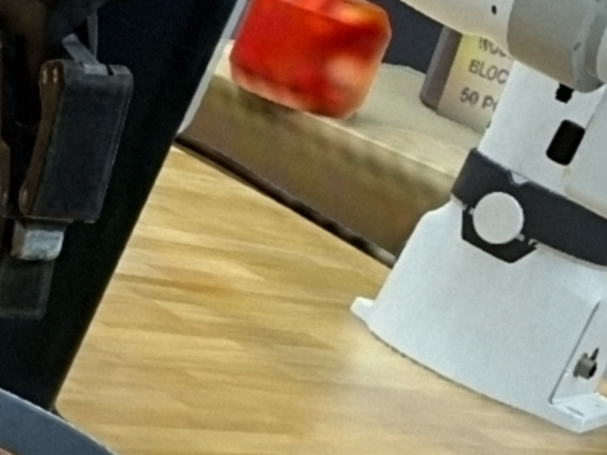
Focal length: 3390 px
The image puts the red round container at (330, 67) at a depth of 277 centimetres.
From the lens, the spot at (275, 340) is about 210 centimetres away.
Seen from the camera, the spot at (403, 84) lies at a depth of 322 centimetres.
The depth of the spot at (505, 423) exceeds that of the spot at (204, 426) by 43 centimetres.
The spot at (346, 352) sits 217 centimetres from the camera.
The camera sees the spot at (155, 310) at a depth of 201 centimetres.
The spot at (313, 220) has a depth from the camera of 261 centimetres.
The distance separating the spot at (346, 352) and the red round container at (330, 67) is roughly 63 centimetres.
